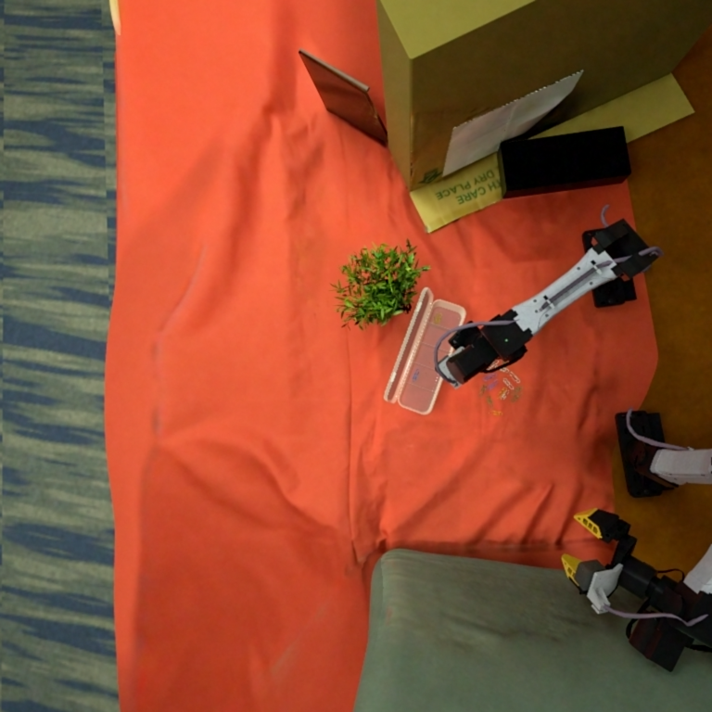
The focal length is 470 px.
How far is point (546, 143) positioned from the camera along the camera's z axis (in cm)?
117.7

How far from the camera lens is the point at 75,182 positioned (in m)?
2.079

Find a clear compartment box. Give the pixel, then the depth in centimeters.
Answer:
(424, 396), 119.7 centimeters

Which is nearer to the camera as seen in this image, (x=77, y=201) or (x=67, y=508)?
(x=67, y=508)

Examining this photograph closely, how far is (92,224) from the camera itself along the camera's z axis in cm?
204.3

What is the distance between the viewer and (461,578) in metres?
0.972

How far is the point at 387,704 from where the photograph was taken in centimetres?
66.2

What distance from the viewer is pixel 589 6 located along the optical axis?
807mm

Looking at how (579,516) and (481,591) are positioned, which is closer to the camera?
(579,516)

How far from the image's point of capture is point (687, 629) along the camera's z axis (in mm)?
677

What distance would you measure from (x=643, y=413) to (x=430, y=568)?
2.052 ft

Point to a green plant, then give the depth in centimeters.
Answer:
(386, 304), 105.6 centimeters

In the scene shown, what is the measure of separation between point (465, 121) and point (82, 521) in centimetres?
199.3

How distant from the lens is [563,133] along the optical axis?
1.233 metres

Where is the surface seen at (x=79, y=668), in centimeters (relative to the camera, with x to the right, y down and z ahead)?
(-107.9, 122.0, 182.0)

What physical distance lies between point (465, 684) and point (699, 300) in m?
1.033

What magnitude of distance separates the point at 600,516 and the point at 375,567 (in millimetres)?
494

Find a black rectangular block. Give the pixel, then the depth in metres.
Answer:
(578, 166), 1.161 metres

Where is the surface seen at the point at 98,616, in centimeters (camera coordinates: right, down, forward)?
(-101.1, 102.6, 183.5)

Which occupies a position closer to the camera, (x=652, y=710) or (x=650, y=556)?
(x=652, y=710)
